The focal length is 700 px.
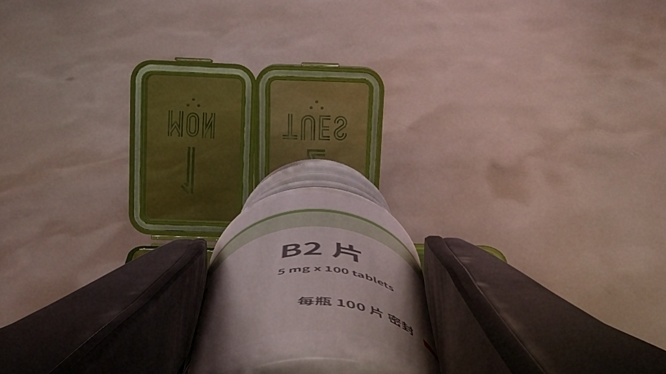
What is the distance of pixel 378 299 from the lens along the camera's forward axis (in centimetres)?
7.1

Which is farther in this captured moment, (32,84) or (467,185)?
(32,84)

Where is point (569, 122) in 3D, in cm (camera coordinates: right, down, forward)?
(8.6, -2.4, 25.6)

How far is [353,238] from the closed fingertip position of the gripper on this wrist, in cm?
1.4

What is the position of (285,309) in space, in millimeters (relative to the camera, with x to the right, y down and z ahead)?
(-5, 12, 68)

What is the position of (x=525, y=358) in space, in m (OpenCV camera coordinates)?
(0.013, 0.011, 0.047)

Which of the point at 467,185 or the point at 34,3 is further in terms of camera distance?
the point at 34,3

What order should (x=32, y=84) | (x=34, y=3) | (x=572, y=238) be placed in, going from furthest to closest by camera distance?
(x=34, y=3), (x=32, y=84), (x=572, y=238)

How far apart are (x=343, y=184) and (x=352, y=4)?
0.252 meters

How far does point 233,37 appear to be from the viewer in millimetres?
300

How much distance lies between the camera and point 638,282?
0.192 metres

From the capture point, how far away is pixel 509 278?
0.067 metres

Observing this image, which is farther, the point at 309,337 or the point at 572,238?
the point at 572,238

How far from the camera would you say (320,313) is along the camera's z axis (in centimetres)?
6.7

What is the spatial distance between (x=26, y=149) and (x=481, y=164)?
0.150m

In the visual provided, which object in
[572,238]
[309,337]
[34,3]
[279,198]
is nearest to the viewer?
[309,337]

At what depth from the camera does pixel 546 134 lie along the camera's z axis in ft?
0.817

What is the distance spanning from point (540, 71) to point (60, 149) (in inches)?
7.32

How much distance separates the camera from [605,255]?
20.0cm

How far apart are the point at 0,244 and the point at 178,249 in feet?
0.444

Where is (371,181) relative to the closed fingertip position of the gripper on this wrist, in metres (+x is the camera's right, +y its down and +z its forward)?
(0.011, -0.014, 0.071)

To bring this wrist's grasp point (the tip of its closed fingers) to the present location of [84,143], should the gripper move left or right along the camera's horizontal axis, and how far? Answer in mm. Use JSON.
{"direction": "left", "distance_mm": 81}

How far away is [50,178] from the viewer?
0.716 ft

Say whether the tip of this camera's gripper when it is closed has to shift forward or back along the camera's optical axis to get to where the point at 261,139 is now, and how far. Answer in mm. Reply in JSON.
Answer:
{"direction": "forward", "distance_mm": 68}

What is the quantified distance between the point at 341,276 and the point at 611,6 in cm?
31.6

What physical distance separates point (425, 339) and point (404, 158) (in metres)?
0.165

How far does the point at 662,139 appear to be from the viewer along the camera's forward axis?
249 millimetres
